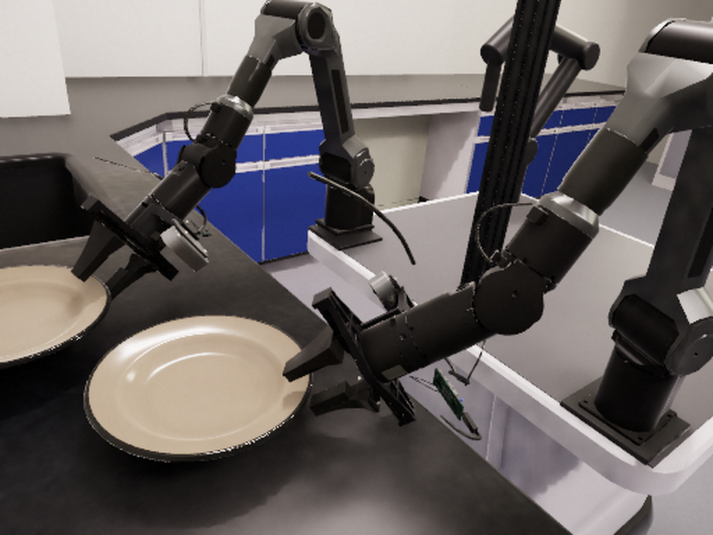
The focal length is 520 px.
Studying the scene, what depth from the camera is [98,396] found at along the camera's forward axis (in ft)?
1.696

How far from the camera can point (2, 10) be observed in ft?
4.881

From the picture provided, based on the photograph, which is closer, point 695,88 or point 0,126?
point 695,88

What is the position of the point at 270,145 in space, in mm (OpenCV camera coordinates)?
(-357, -508, 2183)

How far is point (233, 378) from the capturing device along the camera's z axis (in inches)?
23.34

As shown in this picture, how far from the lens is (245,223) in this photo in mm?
2270

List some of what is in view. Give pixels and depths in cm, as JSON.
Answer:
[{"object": "beige circular plate", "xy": [176, 379], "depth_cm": 58.2}]

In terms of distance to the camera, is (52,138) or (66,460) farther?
(52,138)

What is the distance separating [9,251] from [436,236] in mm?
774

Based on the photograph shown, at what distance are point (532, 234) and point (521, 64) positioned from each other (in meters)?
0.368

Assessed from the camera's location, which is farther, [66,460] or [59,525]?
[66,460]

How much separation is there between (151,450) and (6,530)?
131mm

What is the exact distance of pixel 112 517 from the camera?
459mm

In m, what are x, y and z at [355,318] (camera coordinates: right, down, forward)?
(-0.001, 0.051, 0.529)

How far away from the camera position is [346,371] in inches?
26.19

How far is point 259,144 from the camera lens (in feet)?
7.053

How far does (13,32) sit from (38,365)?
1355mm

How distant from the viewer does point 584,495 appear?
98.5cm
